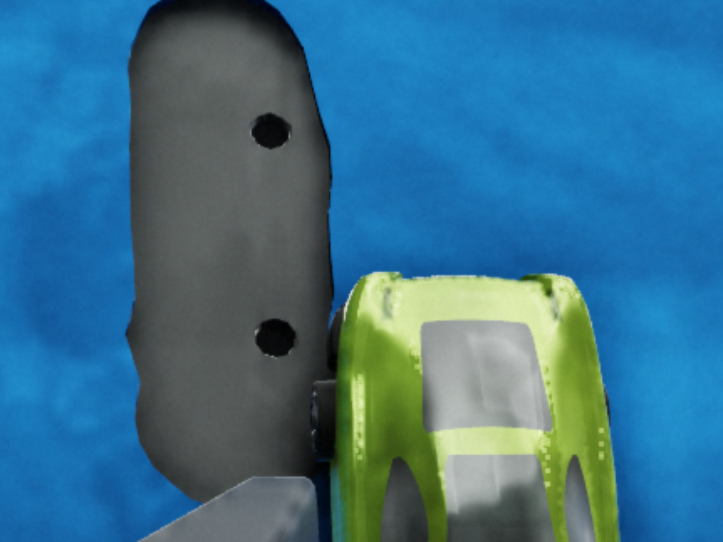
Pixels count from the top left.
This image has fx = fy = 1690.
The surface at (247, 14) lies at a distance from the surface at (619, 104) of about 0.051 m.
The Euclidean distance from the surface at (369, 49) to the surface at (572, 519) measures 0.075 m.
The camera depth at the surface at (369, 49) is 0.228 m.
In camera coordinates, the surface at (619, 104) has a depth of 0.229 m.
The surface at (247, 14) lies at roughly 0.230 m from the camera.
The nearer to the camera, of the surface at (124, 130) and the surface at (572, 519), is the surface at (572, 519).
The range from the camera to the surface at (309, 413) is 0.207 m.
The photo places the surface at (27, 312) at a depth of 0.206 m.
